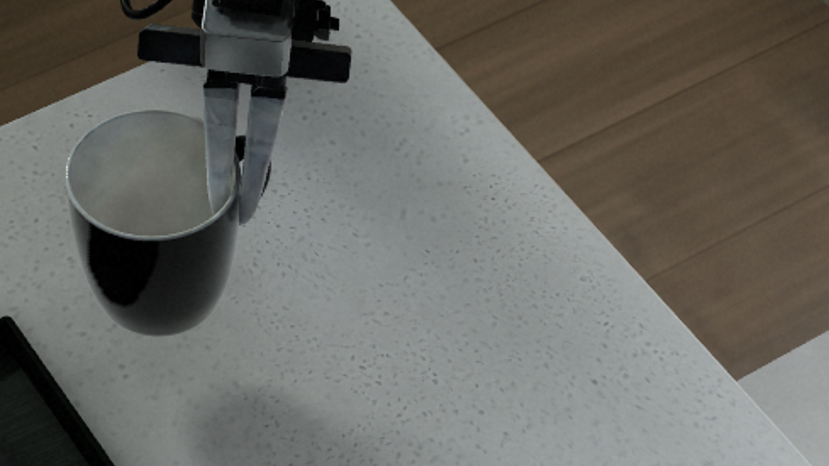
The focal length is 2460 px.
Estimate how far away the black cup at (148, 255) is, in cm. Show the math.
Real size ≈ 12.1 cm
Opposite edges: (143, 335), (158, 108)
Size in the image = √((158 - 143)² + (335 - 108)²) = 227 px
Distance = focal length × real size / size in the image = 2460 × 12.1 / 227 = 131.1 cm
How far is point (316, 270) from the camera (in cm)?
143.0
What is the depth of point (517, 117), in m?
2.660
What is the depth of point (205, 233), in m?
1.259
